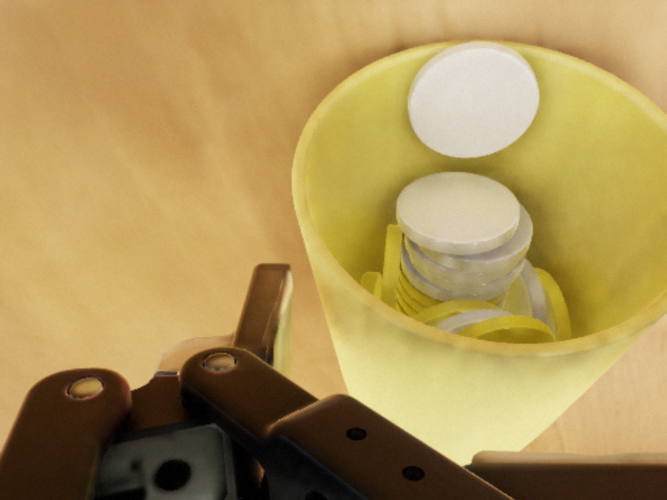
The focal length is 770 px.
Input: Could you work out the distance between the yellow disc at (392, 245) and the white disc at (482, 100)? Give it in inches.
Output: I'd say 1.5 in.
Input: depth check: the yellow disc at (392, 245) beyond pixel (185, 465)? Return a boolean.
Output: true
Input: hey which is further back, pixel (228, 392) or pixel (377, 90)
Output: Pixel (377, 90) is the farther one.
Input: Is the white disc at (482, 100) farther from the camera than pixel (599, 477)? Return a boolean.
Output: true
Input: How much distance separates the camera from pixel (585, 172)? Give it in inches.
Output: Its depth is about 6.9 in.
